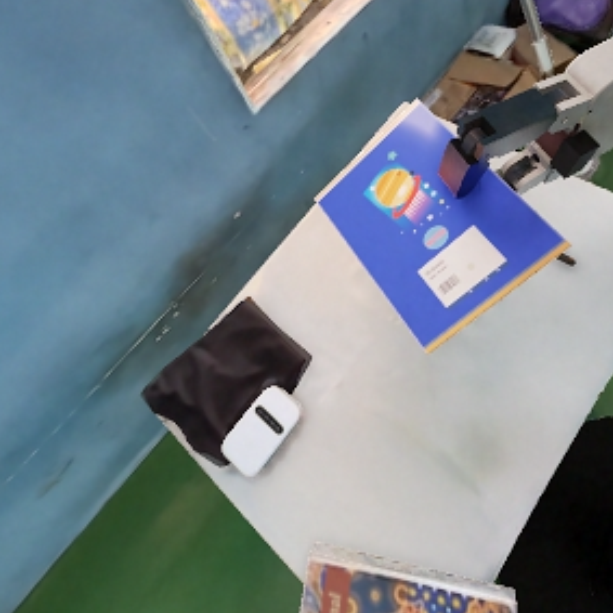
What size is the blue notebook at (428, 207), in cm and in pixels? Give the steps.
Physical size ≈ 22.4 cm
Opposite edges: (376, 138), (499, 301)
Size in pixels = √((499 - 376)² + (301 - 138)²) = 204 px
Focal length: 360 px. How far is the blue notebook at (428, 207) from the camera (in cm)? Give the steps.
Depth = focal length × physical size / size in pixels = 360 × 22.4 / 204 = 39.5 cm
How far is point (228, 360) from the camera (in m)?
0.532
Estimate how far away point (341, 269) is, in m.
0.563
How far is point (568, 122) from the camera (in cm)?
32.8
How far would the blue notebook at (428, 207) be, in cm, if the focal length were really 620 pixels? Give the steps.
Depth = focal length × physical size / size in pixels = 620 × 22.4 / 204 = 68.1 cm
